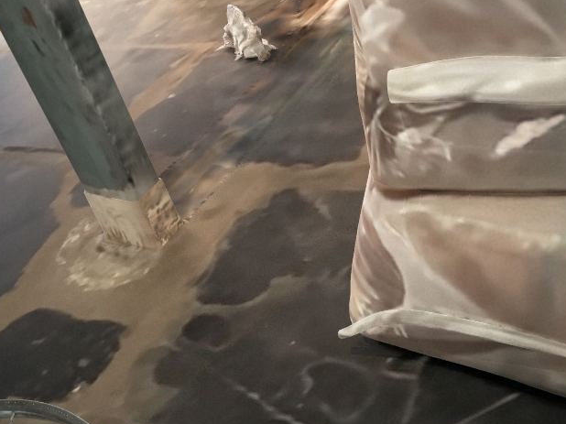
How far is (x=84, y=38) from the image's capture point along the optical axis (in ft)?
3.148

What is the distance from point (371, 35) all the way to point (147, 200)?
1.973ft

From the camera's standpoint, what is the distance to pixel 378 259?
30.88 inches

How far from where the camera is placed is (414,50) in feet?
2.054

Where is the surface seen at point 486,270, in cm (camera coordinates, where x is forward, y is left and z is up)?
(69.2, -21.9, -6.3)

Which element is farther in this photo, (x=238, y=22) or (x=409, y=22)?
(x=238, y=22)

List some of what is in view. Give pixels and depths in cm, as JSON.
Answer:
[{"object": "grey pillar", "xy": [70, 78], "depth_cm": 96.0}, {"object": "silver spoked bicycle wheel", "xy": [63, 418], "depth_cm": 76.6}, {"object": "white crumpled rag", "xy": [239, 35], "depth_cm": 182.1}]

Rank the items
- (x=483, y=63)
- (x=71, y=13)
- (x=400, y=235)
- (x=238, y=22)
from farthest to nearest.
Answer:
(x=238, y=22) > (x=71, y=13) > (x=400, y=235) > (x=483, y=63)

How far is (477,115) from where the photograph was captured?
0.642 metres

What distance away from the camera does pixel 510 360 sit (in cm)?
75.3

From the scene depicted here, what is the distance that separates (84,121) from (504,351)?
0.699m

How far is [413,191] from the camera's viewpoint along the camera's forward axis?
29.02 inches

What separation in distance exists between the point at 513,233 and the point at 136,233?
2.341 feet

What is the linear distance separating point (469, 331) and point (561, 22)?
34.6 centimetres

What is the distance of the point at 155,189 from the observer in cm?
113.7

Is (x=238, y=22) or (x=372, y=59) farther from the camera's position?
(x=238, y=22)

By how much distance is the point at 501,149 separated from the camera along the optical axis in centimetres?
65.7

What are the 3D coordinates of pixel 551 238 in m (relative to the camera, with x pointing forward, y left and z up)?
(0.646, -0.270, -0.027)
